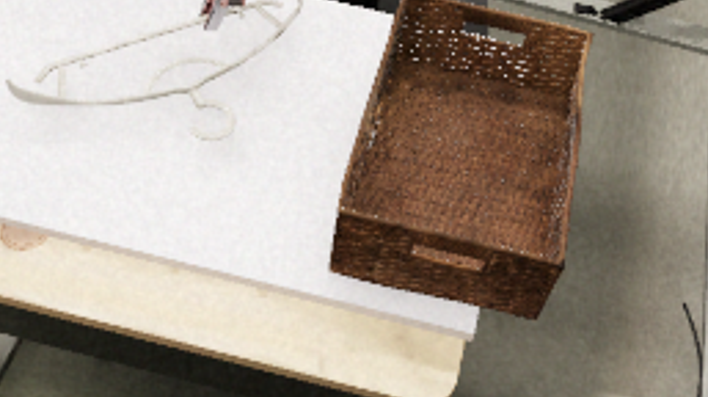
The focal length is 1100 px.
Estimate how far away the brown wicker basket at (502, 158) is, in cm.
130.8
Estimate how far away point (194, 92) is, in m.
1.406
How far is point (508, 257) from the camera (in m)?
1.218
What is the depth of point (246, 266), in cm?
129.3
